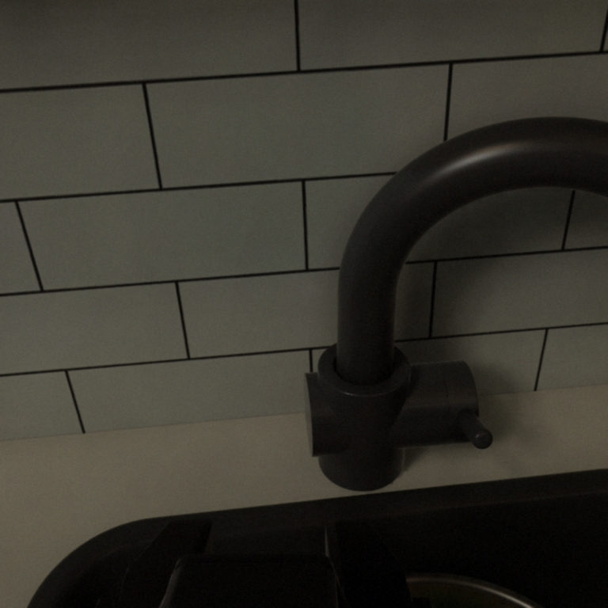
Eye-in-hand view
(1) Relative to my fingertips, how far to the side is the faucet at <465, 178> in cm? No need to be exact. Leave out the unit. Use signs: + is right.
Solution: 5
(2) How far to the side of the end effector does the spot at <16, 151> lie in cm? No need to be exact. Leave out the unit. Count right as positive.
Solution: -8
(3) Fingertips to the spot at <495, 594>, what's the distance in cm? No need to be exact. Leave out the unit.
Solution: 9
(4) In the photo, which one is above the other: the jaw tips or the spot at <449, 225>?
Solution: the spot at <449, 225>
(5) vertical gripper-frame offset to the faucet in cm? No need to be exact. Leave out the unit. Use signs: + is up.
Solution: 10
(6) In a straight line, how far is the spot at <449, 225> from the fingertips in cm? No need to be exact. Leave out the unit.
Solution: 13
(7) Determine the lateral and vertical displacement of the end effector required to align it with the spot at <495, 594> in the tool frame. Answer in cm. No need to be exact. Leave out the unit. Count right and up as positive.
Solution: 7, -4
